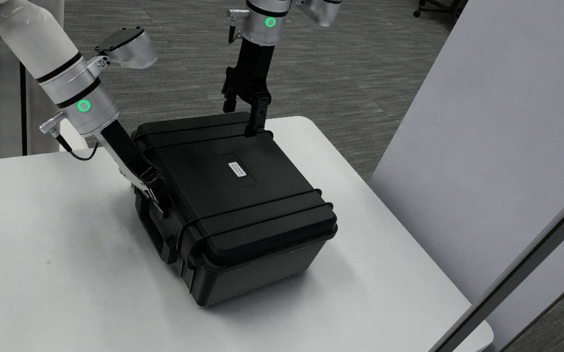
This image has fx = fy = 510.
the spot at pixel (502, 121) camera depth - 0.80 metres
straight-line distance the spot at pixel (520, 230) to the spot at pixel (502, 121) - 0.18 metres
depth to the spot at pixel (443, 191) - 0.92 metres
depth at the spot at pixel (165, 194) - 0.66 metres
the spot at pixel (10, 64) compared to the spot at pixel (520, 230), nearer - The spot at pixel (520, 230)
